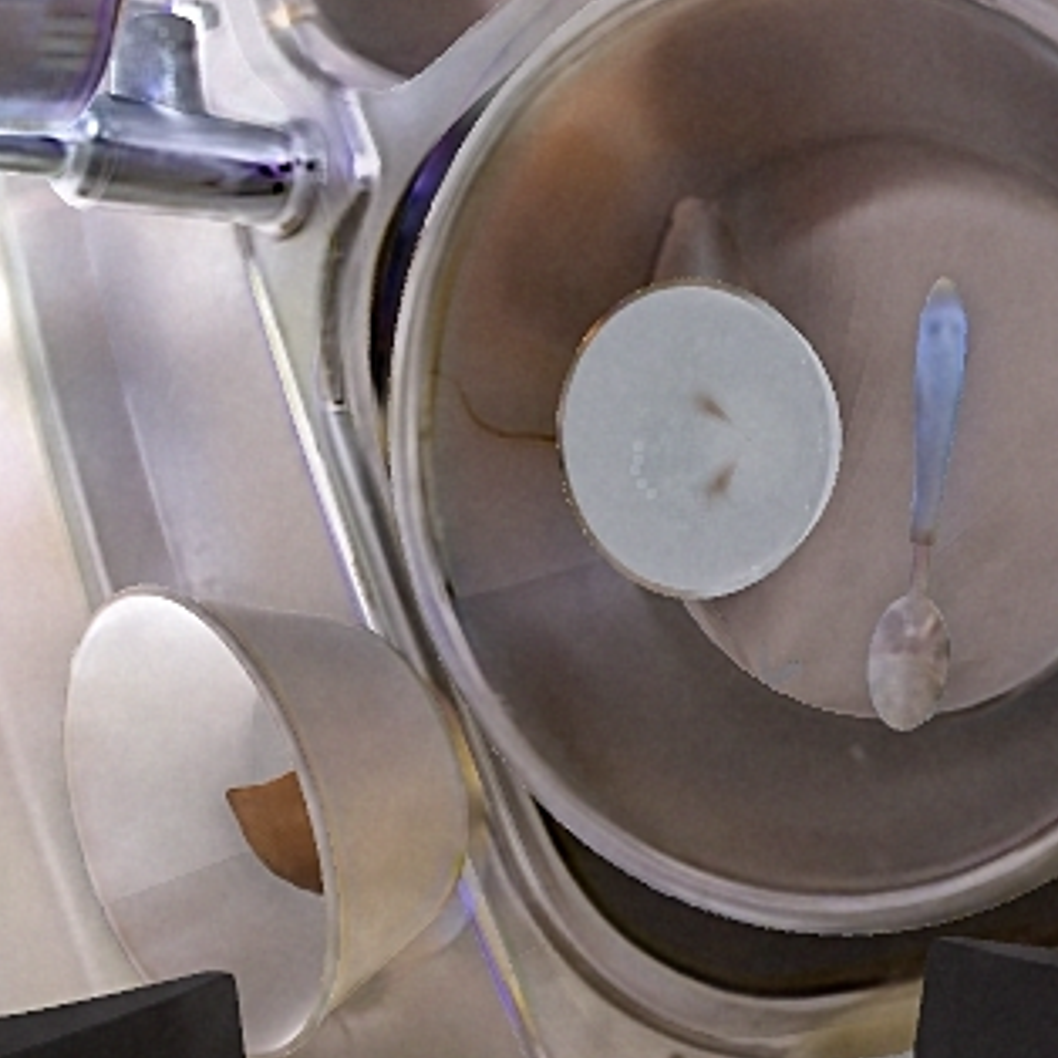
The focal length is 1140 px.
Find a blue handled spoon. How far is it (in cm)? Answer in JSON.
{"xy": [904, 702], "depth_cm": 39.3}
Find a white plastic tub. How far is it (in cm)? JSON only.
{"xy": [338, 692], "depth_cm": 37.0}
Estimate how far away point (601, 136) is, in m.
0.404
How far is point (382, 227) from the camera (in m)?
0.433
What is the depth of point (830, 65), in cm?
36.3
